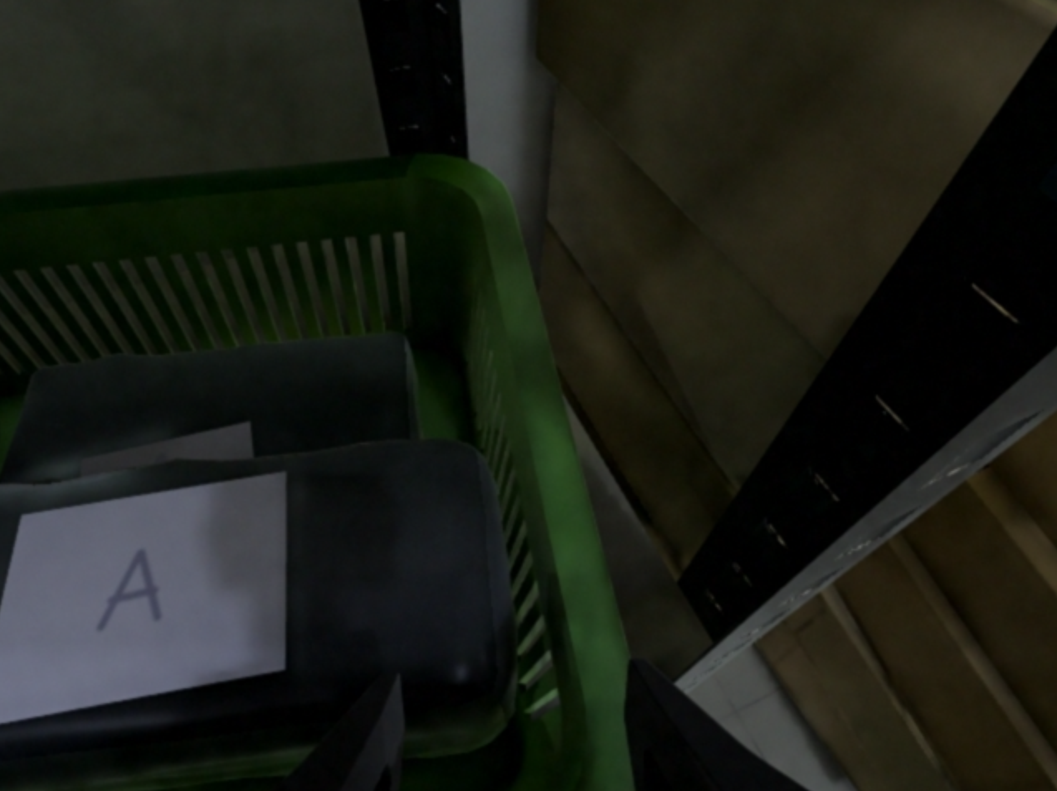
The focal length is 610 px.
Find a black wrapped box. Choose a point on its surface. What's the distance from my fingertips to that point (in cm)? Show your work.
Where the fingertips would meet: at (513, 694), depth ≈ 11.2 cm
Black wrapped box: at (80, 664), depth ≈ 15.3 cm
Forward = object depth - fingertip depth = 15.3 - 11.2 = 4.1 cm
Right of the fingertips ≈ -10.7 cm
Down from the fingertips ≈ 0.8 cm
Distance = √(forward² + right² + down²) = √(4.1² + (-10.7)² + 0.8²) = 11.5 cm
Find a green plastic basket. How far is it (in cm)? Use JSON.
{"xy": [556, 786], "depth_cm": 15.0}
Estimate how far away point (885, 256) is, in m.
0.183
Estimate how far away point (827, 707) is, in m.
0.703
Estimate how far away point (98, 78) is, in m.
0.262
